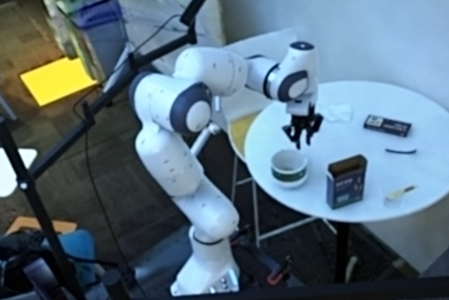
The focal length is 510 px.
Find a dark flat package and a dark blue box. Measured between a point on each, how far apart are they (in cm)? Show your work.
Dark flat package: at (401, 132), depth ≈ 176.7 cm
Dark blue box: at (343, 171), depth ≈ 153.4 cm
Gap across the image ≈ 30.2 cm
Depth gap = 176.7 − 153.4 = 23.3 cm
Distance = √(gap across the image² + depth gap²) = √(30.2² + 23.3²) = 38.1 cm
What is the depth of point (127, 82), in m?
1.524
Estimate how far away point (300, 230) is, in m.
2.911
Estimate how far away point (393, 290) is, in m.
0.873
